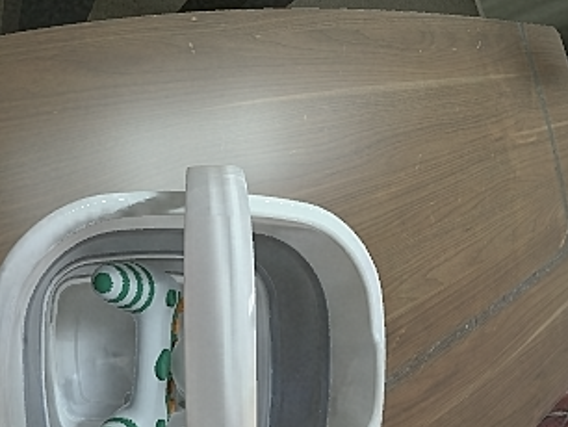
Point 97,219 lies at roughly 8.8 in from the camera.
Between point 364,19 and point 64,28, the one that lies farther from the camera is point 364,19.
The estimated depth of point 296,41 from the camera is 22.1 in.
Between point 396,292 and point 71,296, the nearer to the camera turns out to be point 71,296.
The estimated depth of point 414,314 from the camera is 24.4 in.
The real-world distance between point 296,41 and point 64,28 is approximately 10.4 in.
